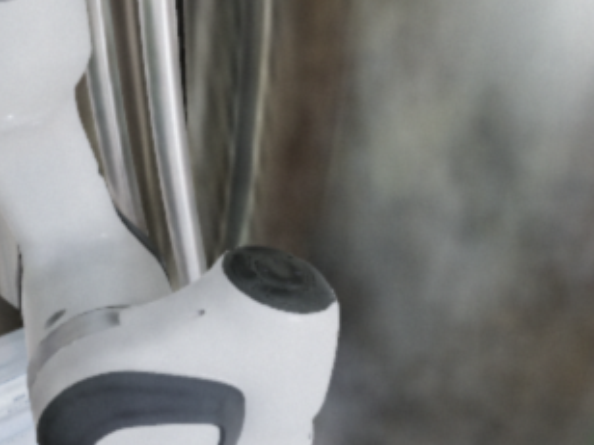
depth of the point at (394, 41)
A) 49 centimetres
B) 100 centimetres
A)
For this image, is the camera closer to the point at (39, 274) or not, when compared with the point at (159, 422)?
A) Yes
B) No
B)
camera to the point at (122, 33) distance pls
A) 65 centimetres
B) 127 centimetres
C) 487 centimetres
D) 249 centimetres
A)
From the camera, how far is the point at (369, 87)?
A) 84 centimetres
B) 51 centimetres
B)
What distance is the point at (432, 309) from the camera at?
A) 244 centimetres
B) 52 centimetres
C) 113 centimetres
B)
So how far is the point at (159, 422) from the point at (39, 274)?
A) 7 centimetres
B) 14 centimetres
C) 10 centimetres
B)
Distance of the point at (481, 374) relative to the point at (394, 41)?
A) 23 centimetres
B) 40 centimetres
A)
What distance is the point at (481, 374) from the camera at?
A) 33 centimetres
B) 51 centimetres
B)
